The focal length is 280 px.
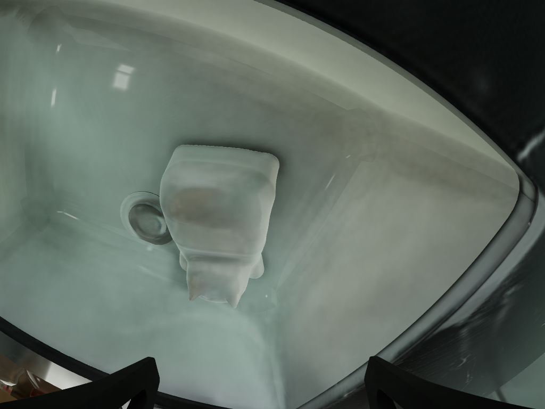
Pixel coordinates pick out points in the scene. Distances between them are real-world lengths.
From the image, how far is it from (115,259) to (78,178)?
10.4 centimetres

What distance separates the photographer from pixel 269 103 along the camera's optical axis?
0.219m

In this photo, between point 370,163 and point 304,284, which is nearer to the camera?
point 370,163

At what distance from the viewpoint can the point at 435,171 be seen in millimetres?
163

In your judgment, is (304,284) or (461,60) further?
(304,284)

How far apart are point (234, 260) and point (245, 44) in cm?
18.3

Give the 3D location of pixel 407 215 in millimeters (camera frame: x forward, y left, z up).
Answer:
(181, -96, -8)

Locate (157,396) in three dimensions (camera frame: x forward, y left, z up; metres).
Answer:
(0.206, 0.109, -0.183)

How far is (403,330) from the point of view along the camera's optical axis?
0.155 metres

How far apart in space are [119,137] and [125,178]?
0.147ft

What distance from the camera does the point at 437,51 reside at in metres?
0.063

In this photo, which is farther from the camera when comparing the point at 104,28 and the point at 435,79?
the point at 104,28

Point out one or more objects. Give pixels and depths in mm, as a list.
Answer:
- white cat figurine [208,222]: 184 mm

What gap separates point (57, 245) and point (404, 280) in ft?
1.207

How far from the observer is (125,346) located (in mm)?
230

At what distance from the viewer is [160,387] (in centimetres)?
21.5

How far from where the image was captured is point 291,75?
0.192 meters

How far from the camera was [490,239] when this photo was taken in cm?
11.8
